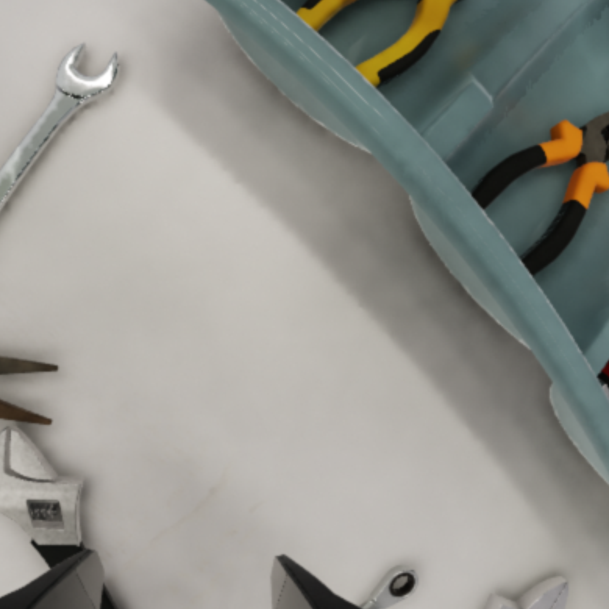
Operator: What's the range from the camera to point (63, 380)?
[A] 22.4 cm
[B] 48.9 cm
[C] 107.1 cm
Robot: A
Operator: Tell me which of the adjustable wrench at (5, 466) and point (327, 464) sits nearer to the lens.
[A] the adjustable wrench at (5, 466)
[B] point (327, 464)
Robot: A
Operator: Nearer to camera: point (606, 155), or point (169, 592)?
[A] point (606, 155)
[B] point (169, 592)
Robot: B
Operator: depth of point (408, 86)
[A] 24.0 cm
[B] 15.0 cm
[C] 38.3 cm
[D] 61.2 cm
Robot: A
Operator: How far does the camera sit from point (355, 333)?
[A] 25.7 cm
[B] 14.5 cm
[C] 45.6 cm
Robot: A
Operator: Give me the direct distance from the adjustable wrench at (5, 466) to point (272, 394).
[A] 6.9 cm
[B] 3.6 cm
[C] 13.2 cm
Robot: C
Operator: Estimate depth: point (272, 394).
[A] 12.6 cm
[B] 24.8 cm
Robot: B
